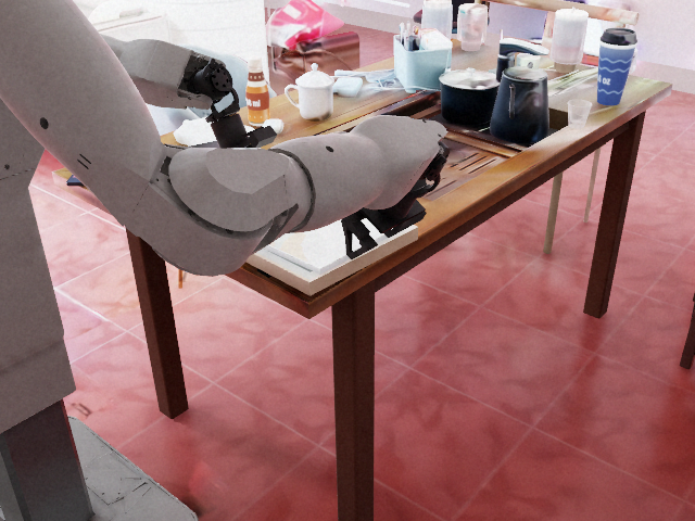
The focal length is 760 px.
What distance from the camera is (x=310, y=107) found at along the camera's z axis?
6.207 feet

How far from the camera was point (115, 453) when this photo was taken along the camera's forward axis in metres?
1.622

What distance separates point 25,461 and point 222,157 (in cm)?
86.2

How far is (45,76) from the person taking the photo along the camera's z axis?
0.693 metres

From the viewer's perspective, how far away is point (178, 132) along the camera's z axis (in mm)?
1782

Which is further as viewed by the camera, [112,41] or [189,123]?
[189,123]

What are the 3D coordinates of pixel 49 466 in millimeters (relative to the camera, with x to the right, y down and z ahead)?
(-527, 364, 1358)

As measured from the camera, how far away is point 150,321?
6.257 ft

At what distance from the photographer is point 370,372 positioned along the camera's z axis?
1.453 meters

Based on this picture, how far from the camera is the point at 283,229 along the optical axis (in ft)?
2.656

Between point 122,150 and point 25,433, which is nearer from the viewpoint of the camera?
point 122,150

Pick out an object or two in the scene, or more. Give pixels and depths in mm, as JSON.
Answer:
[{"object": "black kettle", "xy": [521, 101], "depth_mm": 1859}, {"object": "cookware", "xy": [476, 78], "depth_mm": 1999}, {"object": "light blue pen box", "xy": [409, 76], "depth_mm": 2069}, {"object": "blue paper coffee cup", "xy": [614, 66], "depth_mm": 1933}, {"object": "white lidded mug", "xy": [308, 106], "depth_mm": 1891}, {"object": "orange drink bottle", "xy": [257, 112], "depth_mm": 1866}]

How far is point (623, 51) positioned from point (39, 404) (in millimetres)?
1569

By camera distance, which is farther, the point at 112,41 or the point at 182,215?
the point at 112,41

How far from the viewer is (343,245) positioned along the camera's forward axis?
126.4cm

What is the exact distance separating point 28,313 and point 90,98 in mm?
604

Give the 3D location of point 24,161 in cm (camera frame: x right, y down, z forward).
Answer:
(-46.1, -14.2, 109.7)

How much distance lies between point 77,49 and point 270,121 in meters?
1.163
